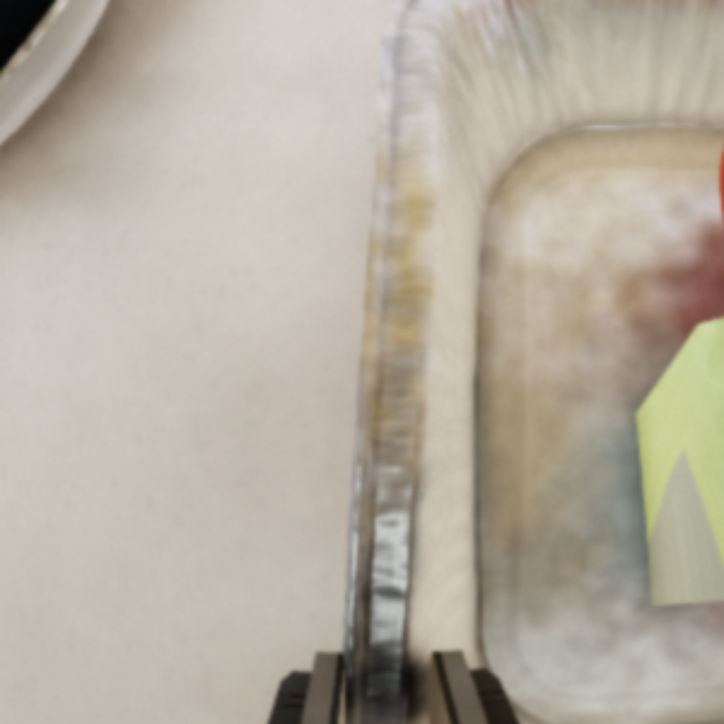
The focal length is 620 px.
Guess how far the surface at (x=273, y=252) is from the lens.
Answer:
Depth: 21.0 centimeters.
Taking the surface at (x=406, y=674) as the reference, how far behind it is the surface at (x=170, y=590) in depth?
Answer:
by 8.1 centimeters
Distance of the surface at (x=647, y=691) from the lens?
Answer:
Estimated at 16.0 centimeters.
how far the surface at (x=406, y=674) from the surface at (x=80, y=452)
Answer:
They're about 15.4 centimeters apart.
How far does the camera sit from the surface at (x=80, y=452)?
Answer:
Close to 21.8 centimeters.
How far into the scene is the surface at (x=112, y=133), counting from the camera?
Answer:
About 23.7 centimeters from the camera.
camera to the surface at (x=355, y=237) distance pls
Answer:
20.4 centimeters from the camera.
